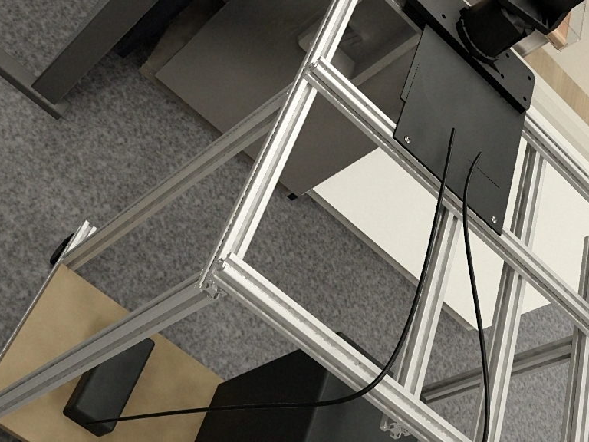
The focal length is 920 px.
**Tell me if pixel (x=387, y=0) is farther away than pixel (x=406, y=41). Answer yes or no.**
no

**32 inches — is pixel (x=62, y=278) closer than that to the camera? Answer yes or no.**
no

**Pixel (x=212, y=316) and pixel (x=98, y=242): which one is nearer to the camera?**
pixel (x=98, y=242)

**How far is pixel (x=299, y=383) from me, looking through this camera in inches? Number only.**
43.7

